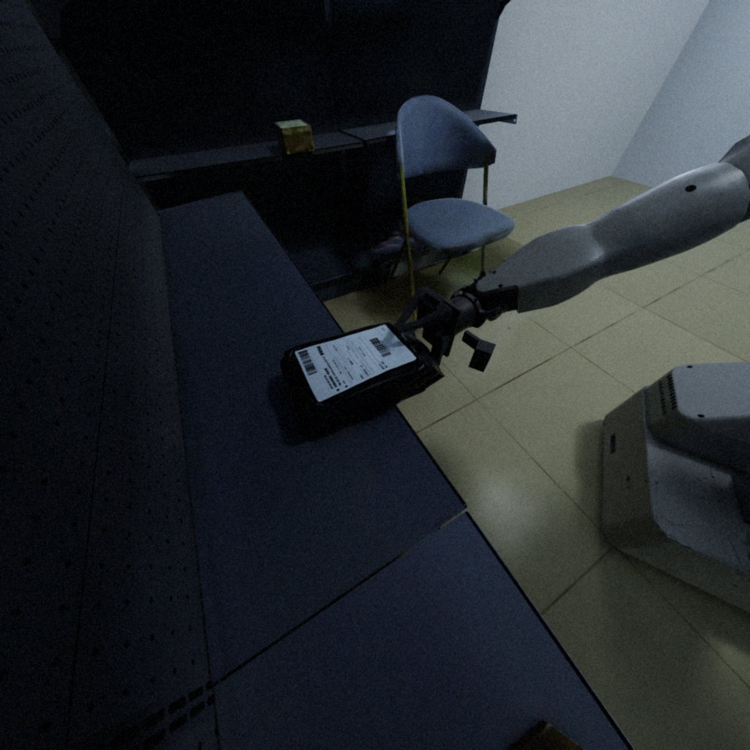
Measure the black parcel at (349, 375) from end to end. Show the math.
Actual size ≈ 22.3 cm
Edges: (291, 397), (427, 347)
Size in pixels = sqrt((427 - 291)^2 + (397 - 347)^2) = 145 px
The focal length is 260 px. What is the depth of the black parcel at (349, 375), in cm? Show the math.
Depth = focal length * actual size / size in pixels = 260 * 22.3 / 145 = 40.0 cm
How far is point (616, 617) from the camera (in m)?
0.707
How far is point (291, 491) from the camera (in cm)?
32.8
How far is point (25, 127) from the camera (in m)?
0.346
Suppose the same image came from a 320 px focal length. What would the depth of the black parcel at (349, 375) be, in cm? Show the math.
Depth = focal length * actual size / size in pixels = 320 * 22.3 / 145 = 49.2 cm
